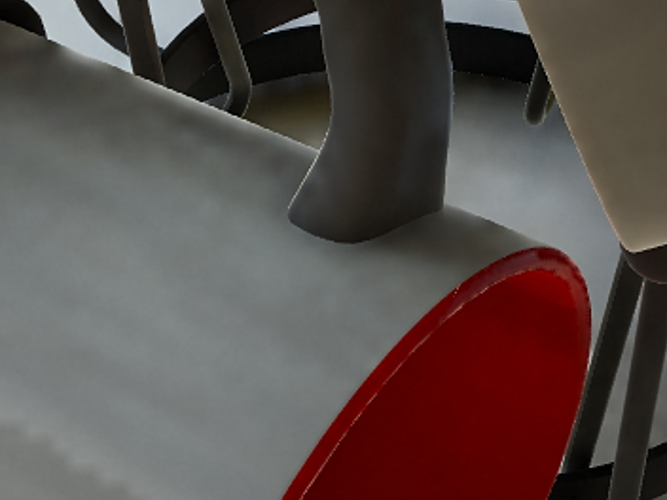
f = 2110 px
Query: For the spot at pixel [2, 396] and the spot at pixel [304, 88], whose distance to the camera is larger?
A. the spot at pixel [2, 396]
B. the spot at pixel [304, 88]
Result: B.
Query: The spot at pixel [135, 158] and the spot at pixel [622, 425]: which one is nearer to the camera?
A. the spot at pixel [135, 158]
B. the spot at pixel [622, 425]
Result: A.
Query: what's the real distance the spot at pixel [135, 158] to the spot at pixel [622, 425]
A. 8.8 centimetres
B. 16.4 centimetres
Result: A.
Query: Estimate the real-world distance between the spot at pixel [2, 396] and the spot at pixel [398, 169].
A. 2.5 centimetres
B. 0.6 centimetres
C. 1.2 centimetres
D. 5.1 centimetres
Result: D.
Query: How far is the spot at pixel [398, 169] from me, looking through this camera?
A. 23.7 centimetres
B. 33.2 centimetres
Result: A.
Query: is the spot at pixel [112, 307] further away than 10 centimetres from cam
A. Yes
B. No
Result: A.
